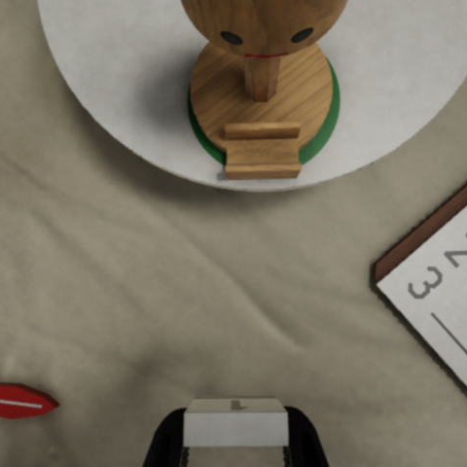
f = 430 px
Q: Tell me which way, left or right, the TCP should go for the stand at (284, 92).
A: right
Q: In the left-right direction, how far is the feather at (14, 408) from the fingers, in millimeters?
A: 122 mm to the left
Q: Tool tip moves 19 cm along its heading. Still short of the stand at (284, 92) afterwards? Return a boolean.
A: false
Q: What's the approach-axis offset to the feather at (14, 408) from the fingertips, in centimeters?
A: 7.5 cm
